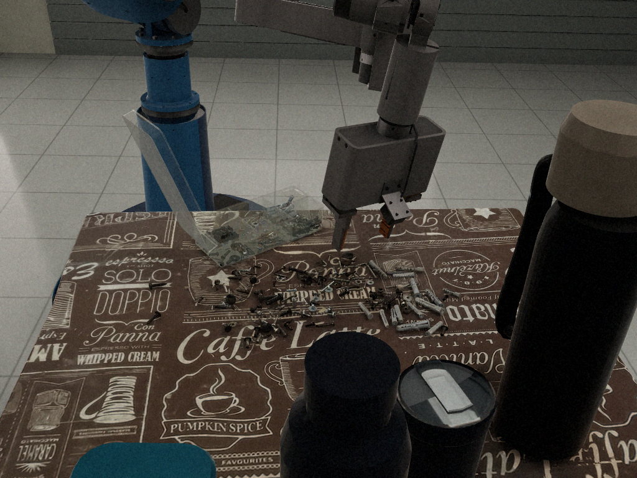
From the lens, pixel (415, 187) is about 784 mm away.
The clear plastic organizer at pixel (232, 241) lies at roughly 871 mm from the camera.
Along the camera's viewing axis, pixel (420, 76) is 670 mm out.
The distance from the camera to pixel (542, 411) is 588 mm.
